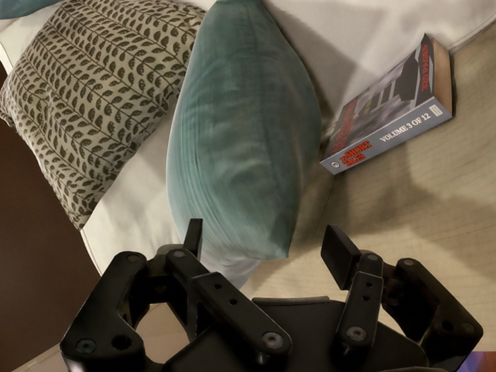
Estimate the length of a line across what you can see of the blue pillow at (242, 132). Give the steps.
Actual size ~ 16.4 cm
Opposite edges: (174, 113), (317, 154)
Size in the image = sqrt((317 - 174)**2 + (154 - 113)**2) = 149 px
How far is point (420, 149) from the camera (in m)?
0.192
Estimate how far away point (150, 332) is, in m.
1.687
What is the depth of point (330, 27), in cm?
29.5
